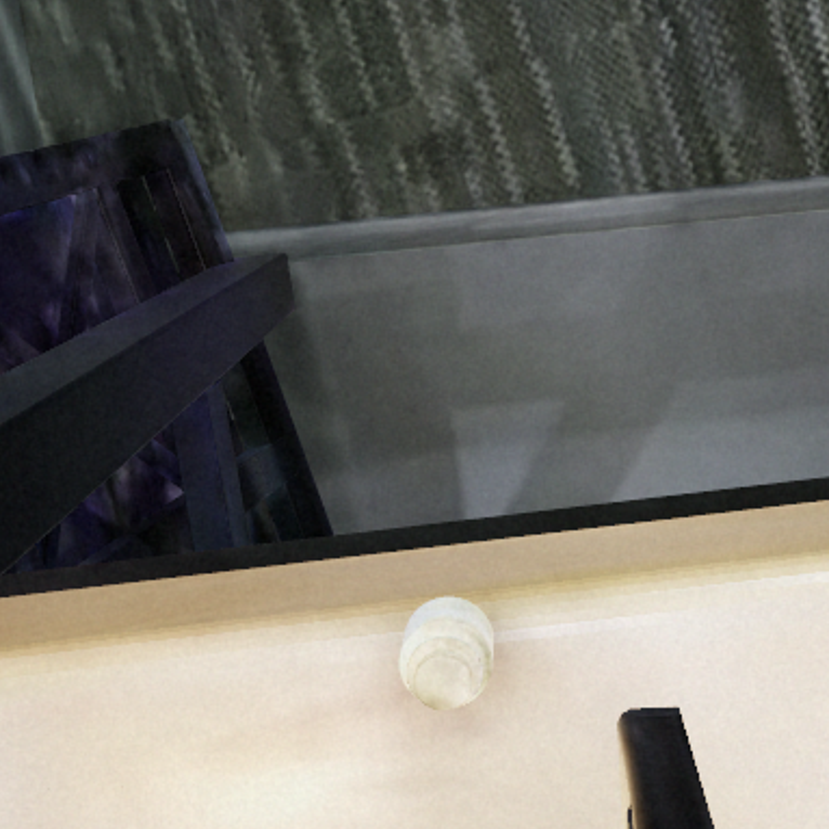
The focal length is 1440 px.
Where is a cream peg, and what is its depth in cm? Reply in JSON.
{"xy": [459, 637], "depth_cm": 21.4}
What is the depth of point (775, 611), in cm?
22.8
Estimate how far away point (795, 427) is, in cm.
122.9
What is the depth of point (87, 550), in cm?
97.3
